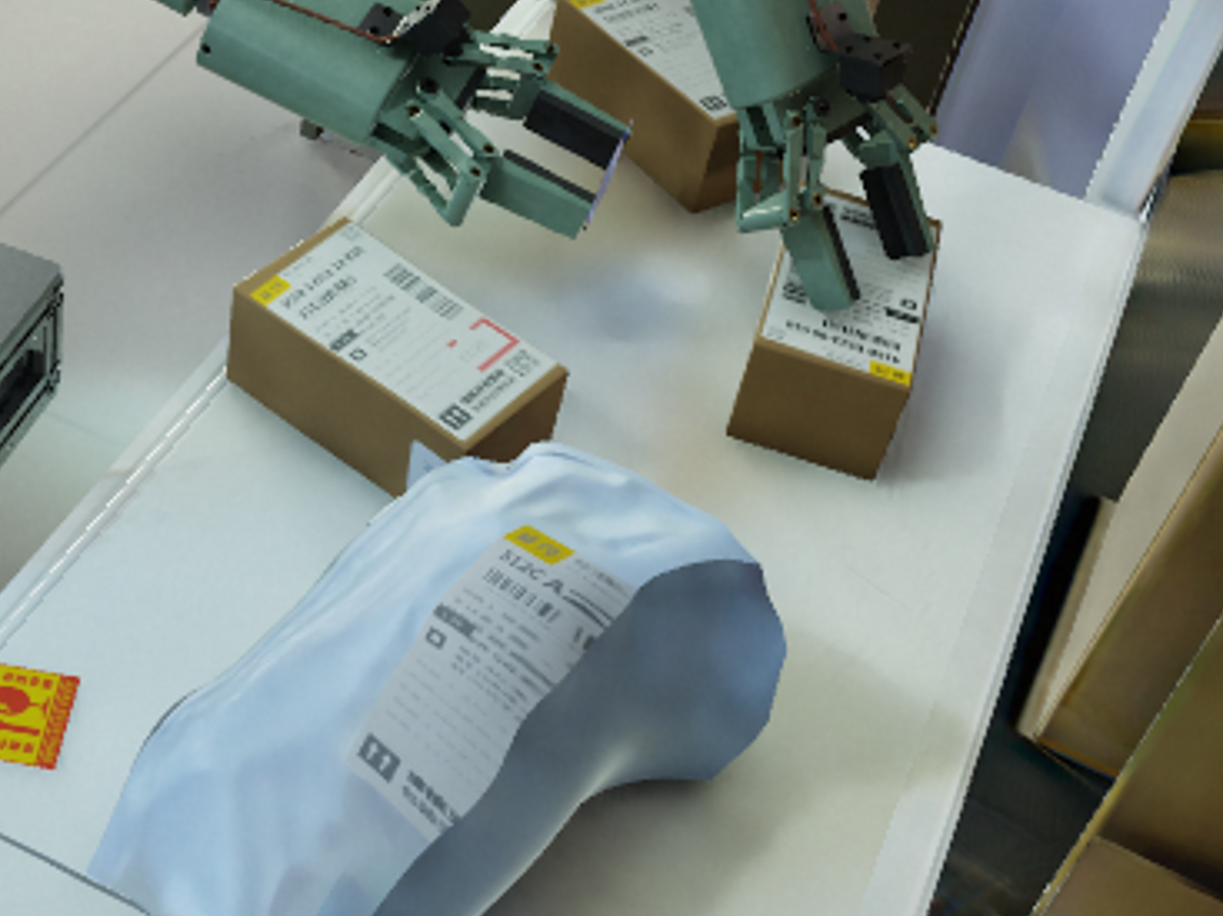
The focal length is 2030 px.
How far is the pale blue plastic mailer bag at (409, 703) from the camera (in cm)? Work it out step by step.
True size ≈ 13.2 cm
Edge pixels: (306, 593), (544, 848)
Size in pixels = √((544 − 306)² + (848 − 593)²) = 349 px
Distance = focal length × true size / size in pixels = 2030 × 13.2 / 349 = 76.8 cm
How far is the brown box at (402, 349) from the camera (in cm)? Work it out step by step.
True size ≈ 9.7 cm
Edge pixels: (331, 452), (446, 286)
Size in pixels = √((446 − 331)² + (452 − 286)²) = 202 px
Distance = focal length × true size / size in pixels = 2030 × 9.7 / 202 = 97.5 cm
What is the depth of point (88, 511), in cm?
93.2
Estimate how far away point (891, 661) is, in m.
0.93
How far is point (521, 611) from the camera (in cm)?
75.2
